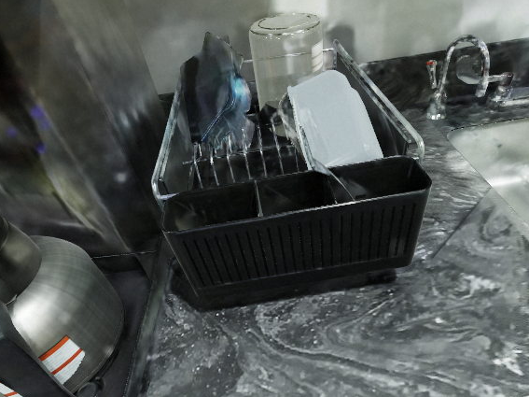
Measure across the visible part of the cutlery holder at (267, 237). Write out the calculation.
True span ≈ 24.4 cm
Edge pixels: (171, 249), (426, 207)
Span in pixels = sqrt((426 - 171)^2 + (249 - 207)^2) = 258 px
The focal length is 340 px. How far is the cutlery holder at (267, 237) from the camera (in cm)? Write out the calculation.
Depth = focal length * true span / span in pixels = 340 * 24.4 / 258 = 32.2 cm
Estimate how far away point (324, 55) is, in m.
0.67
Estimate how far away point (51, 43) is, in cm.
29.4
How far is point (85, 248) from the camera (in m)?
0.44
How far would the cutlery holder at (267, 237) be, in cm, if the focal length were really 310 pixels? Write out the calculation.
Depth = focal length * true span / span in pixels = 310 * 24.4 / 258 = 29.3 cm
